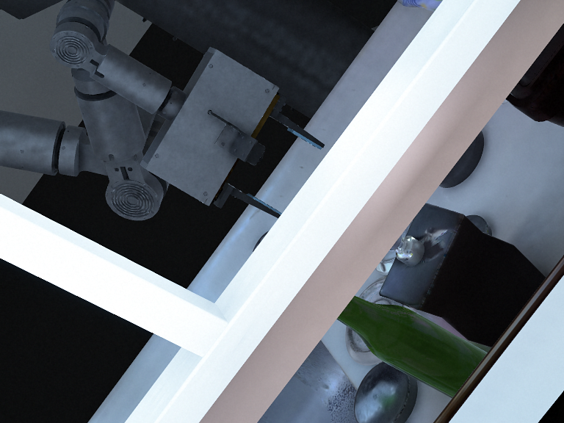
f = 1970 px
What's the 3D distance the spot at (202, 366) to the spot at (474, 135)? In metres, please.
Roughly 0.32 m in a straight line.
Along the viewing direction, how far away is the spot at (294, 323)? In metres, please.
It's about 1.72 m away.
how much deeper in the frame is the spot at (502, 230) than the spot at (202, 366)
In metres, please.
Close to 0.39 m.
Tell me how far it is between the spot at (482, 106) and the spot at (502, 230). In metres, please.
About 0.50 m.
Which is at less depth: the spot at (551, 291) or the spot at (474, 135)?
The spot at (474, 135) is in front.
